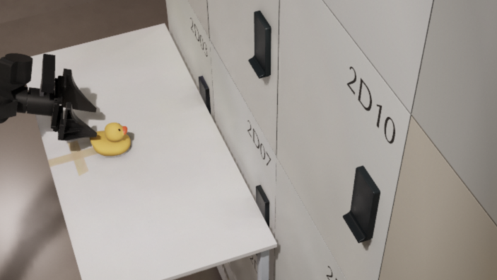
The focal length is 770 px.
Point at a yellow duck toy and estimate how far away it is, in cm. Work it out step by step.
Pixel: (111, 139)
Opposite edges: (91, 145), (127, 135)
Size in pixels = √((127 - 91)² + (145 - 135)²) = 37 px
Real size ≈ 8.6 cm
Distance from the camera = focal length × real size / size in pixels = 770 × 8.6 / 37 = 179.0 cm
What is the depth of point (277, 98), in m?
1.333
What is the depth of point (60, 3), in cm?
346.9
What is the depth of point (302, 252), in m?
1.448
